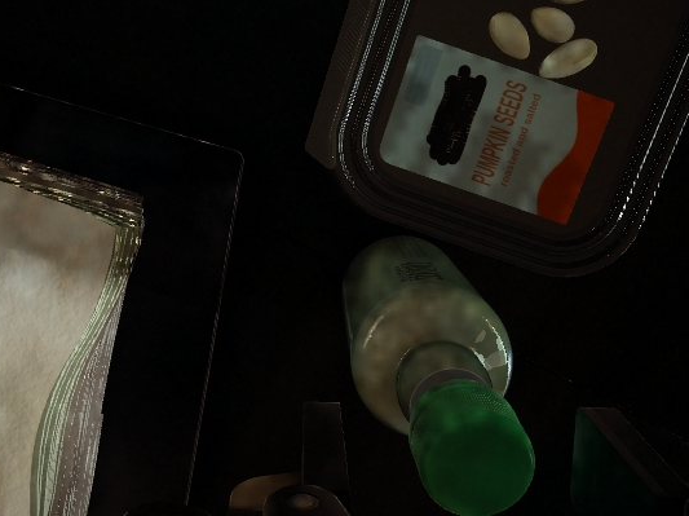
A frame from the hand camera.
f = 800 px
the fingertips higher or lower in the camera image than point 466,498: higher
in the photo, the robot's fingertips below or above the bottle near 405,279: below
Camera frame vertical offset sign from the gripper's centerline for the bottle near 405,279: up
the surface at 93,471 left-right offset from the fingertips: left: 11.1 centimeters
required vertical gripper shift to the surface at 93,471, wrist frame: down: 7.8 centimeters
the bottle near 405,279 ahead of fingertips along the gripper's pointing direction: 8.6 centimeters
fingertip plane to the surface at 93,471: 13.1 centimeters
